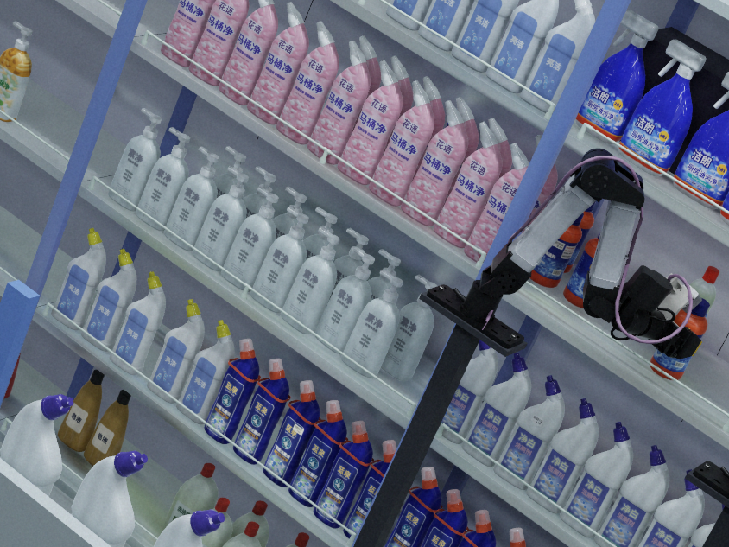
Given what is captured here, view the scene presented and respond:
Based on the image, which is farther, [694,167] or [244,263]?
[244,263]

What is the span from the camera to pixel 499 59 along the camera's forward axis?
3.95m

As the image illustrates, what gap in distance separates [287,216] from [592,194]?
3.179 ft

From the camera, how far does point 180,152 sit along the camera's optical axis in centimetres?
444.3

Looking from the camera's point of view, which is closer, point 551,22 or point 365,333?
point 551,22

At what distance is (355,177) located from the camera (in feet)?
13.70

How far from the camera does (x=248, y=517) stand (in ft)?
15.14

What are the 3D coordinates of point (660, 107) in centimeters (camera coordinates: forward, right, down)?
(379.8, 56.5, -31.7)

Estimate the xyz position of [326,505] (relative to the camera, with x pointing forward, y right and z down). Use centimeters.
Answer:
(435.5, -8.2, 50.9)

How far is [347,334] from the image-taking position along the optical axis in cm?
429.1

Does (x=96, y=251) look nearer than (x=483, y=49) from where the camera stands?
No

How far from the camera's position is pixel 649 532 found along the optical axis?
3.95 meters

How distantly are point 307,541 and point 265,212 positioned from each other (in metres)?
0.78

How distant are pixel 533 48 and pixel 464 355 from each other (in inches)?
24.53

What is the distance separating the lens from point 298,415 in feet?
14.33

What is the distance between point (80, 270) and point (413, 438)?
1098mm

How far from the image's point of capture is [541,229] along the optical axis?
12.156 feet
